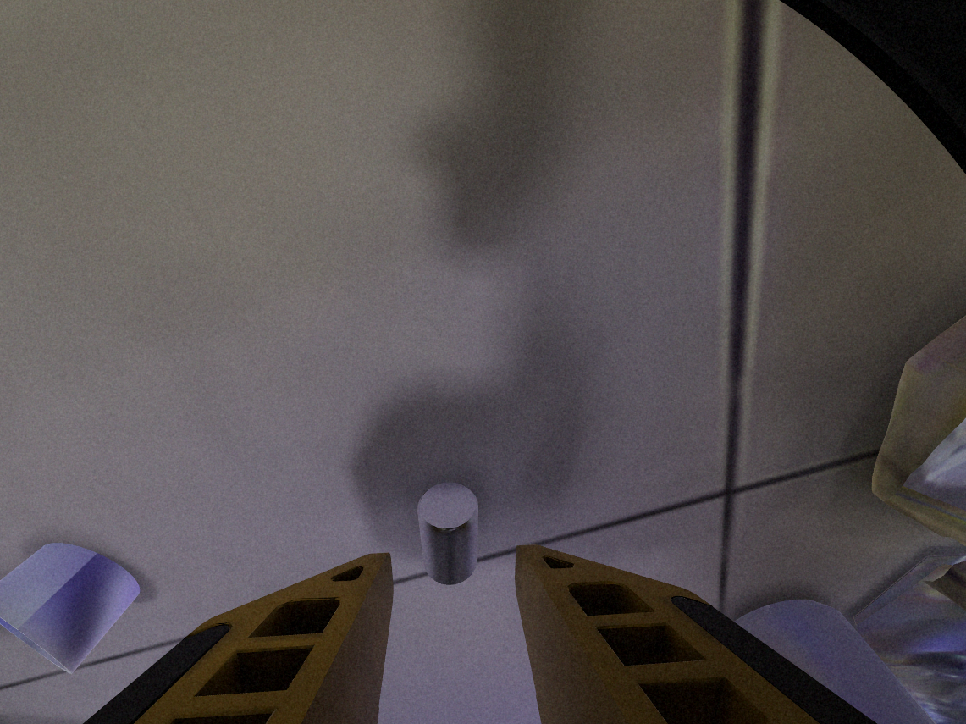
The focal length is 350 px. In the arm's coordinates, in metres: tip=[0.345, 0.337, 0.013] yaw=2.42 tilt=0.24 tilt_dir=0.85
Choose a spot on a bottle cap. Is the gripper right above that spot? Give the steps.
Bottle cap: at (42, 597)
Where the gripper would land: (453, 554)
Offset right in the image ≈ -0.112 m
Offset up in the image ≈ -0.013 m
Image right, in the arm's axes = (cos(yaw), sin(yaw)) = (cos(2.42), sin(2.42)) = (-0.751, 0.661)
Image up, in the arm's axes = (-sin(yaw), cos(yaw)) = (-0.661, -0.751)
Move = offset right × image right + offset up × image up = -0.112 × (-0.751, 0.661) + (-0.013) × (-0.661, -0.751) = (0.093, -0.064) m
Goal = tip + move = (0.345, 0.337) + (0.093, -0.064) = (0.438, 0.273) m
Length of the move = √(0.093² + (-0.064)²) = 0.113 m
Lined up (within 0.02 m)? 0.113 ≥ 0.02, so no
